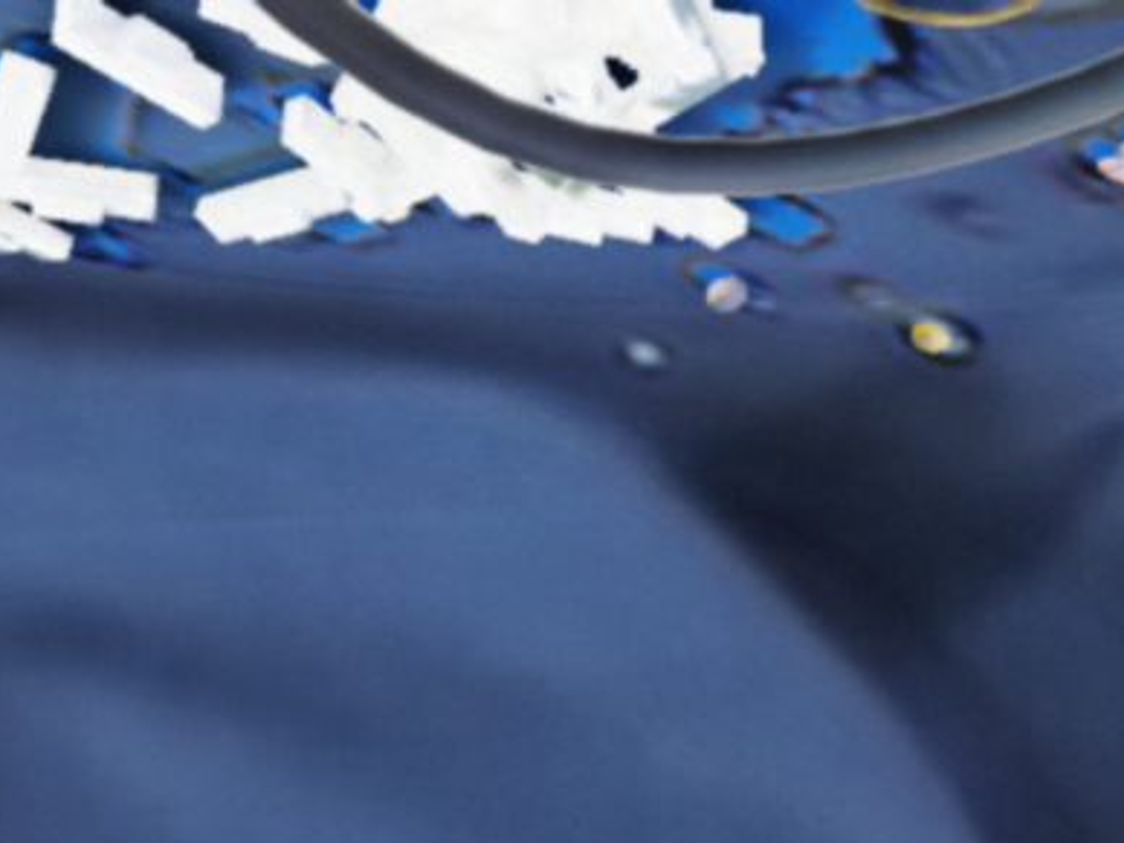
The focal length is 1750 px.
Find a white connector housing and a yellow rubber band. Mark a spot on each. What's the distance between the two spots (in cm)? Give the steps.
White connector housing: pixel (123, 39), depth ≈ 26.8 cm
Yellow rubber band: pixel (954, 18), depth ≈ 26.7 cm
Difference across the image ≈ 12.7 cm
Depth difference = 26.8 - 26.7 = 0.1 cm
Straight-line distance = √(difference across the image² + depth difference²) = √(12.7² + 0.1²) = 12.7 cm
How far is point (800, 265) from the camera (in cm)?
34.8
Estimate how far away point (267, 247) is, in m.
0.337
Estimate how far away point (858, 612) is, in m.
0.361
